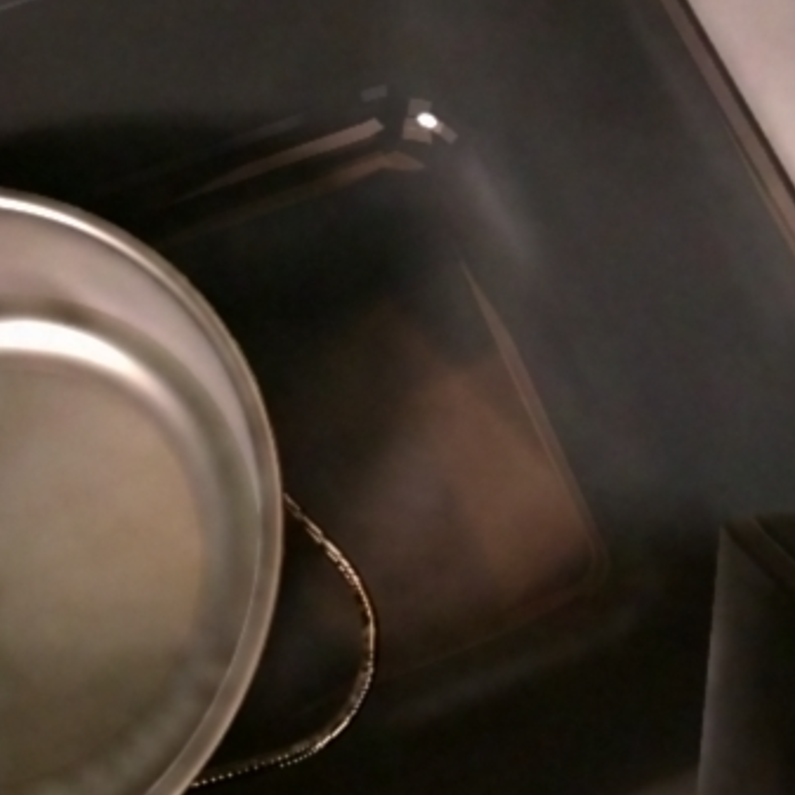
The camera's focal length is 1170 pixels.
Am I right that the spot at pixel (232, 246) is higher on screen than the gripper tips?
Yes.
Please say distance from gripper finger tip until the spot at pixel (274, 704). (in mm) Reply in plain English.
The distance separating the spot at pixel (274, 704) from the fingertips is 161mm.
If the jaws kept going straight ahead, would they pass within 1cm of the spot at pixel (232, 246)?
No.
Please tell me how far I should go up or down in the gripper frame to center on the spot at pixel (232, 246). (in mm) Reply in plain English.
The up/down move of the end effector in its own frame that lines it up with the spot at pixel (232, 246) is 15mm down.
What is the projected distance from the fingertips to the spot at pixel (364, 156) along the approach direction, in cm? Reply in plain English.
Moving straight along its axis, the tool tip reaches the level of the spot at pixel (364, 156) after 19.6cm.
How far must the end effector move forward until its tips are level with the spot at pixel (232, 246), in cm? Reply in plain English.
The remaining forward travel before the fingers are even with the spot at pixel (232, 246) is 18.5cm.
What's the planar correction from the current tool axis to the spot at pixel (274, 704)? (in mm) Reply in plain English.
The sideways and vertical offset from the gripper's axis to the spot at pixel (274, 704) is 12mm left and 94mm down.
